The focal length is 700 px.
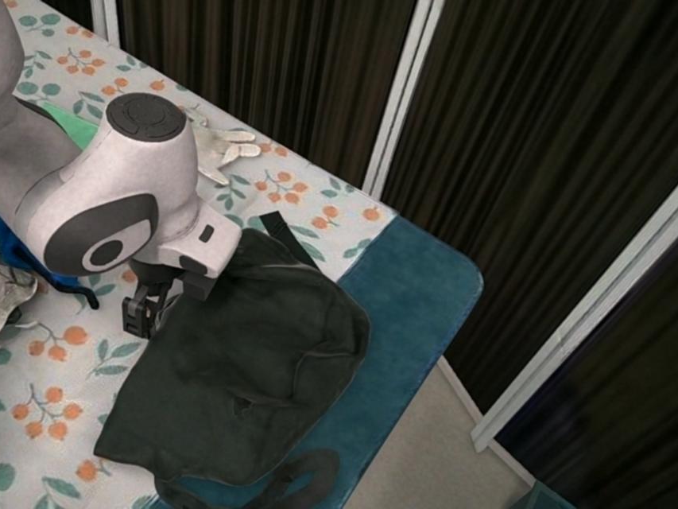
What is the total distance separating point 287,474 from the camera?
828 millimetres

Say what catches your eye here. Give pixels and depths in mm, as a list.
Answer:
- black shoulder bag [254, 398]: 819 mm

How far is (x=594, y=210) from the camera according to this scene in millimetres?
1145

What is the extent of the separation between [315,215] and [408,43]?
563 millimetres

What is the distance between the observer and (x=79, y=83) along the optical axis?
115.4 centimetres

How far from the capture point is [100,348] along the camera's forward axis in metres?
0.88

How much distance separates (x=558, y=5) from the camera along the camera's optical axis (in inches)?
43.00

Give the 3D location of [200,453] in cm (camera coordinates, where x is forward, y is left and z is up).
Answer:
(77.1, 15.4, -22.2)

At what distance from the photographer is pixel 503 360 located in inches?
59.09

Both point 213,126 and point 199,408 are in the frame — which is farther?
point 213,126

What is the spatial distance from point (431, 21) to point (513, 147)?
0.31m

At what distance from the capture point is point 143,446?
30.68 inches

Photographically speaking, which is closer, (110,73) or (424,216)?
(110,73)

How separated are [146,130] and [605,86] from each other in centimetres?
74.3

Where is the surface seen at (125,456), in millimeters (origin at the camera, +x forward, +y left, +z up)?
(776, 241, -227)

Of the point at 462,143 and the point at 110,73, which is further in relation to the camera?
the point at 462,143

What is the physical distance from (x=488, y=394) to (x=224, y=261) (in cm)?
103.5

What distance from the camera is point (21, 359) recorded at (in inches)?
33.66
